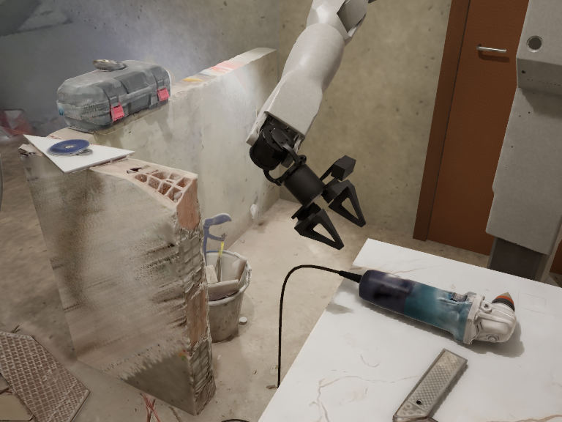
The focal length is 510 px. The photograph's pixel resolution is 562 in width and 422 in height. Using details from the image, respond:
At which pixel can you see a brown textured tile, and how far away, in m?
(27, 373), 1.912 m

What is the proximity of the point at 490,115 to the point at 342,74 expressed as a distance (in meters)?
0.72

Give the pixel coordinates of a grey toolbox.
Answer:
[108, 102]

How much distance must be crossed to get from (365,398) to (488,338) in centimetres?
23.9

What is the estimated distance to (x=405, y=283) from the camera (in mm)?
914

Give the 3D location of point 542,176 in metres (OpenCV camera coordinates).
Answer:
(0.608, -0.079, 1.195)

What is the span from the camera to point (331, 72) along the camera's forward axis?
1.04m

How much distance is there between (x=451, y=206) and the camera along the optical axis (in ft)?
8.32

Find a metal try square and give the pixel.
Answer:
(421,396)

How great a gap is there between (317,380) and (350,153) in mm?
2004

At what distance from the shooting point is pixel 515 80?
7.028ft

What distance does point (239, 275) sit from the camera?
205.7 cm

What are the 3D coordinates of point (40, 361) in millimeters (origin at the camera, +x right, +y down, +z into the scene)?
(-918, 574, 1963)

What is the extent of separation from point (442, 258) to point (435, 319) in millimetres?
234

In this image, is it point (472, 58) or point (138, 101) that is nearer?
point (138, 101)

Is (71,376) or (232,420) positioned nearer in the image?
(232,420)

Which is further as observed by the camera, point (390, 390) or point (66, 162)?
point (66, 162)

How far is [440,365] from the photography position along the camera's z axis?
0.82 metres

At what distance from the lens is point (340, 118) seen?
2.63 metres

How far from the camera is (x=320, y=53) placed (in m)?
1.02
